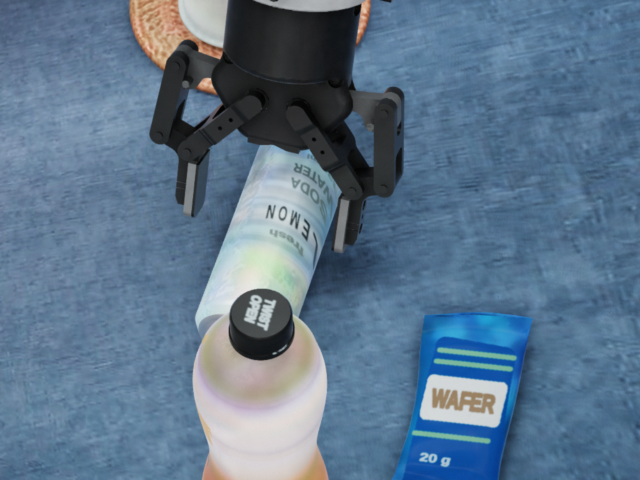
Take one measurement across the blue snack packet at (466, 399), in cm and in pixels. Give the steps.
True size ≈ 5.6 cm
Opposite edges: (416, 389), (513, 409)
Size in pixels = √((513 - 416)² + (409 - 389)²) = 99 px
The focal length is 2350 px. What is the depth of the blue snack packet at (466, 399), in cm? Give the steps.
Depth = focal length · true size / size in pixels = 2350 · 5.6 / 99 = 132.9 cm
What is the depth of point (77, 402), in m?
1.362
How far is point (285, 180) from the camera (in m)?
1.382
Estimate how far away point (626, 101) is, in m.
1.482
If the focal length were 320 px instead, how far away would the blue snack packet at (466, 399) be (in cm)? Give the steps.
Depth = focal length · true size / size in pixels = 320 · 5.6 / 99 = 18.1 cm
